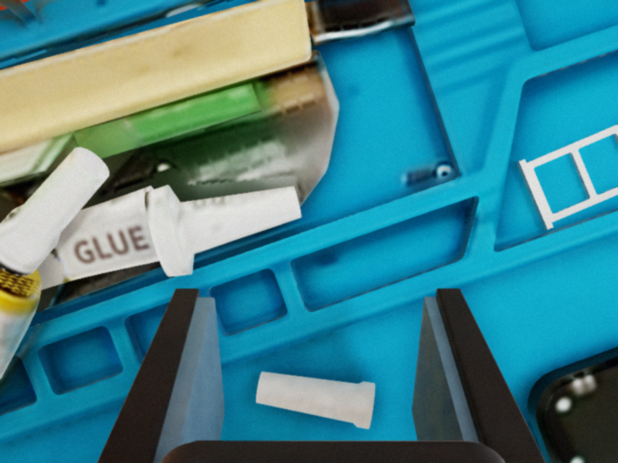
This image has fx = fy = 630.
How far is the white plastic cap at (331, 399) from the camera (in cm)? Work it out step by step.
True size: about 2.5 cm
Edges: (257, 387), (373, 406)
Size in the image = sqrt((373 - 257)^2 + (406 - 387)^2) = 118 px
Depth = focal length * true size / size in the image = 630 * 2.5 / 118 = 13.3 cm
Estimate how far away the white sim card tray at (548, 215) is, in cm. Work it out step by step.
True size: about 1.4 cm
Edges: (567, 145), (590, 205)
Size in the image = sqrt((590 - 567)^2 + (205 - 145)^2) = 64 px
Depth = focal length * true size / size in the image = 630 * 1.4 / 64 = 13.8 cm
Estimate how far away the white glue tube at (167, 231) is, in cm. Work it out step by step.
True size: about 1.8 cm
Edges: (163, 186), (172, 276)
Size in the image = sqrt((172 - 163)^2 + (276 - 186)^2) = 90 px
Depth = focal length * true size / size in the image = 630 * 1.8 / 90 = 12.6 cm
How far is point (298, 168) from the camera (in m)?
0.136
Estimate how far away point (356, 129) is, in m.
0.141
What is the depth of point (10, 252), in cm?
11.3
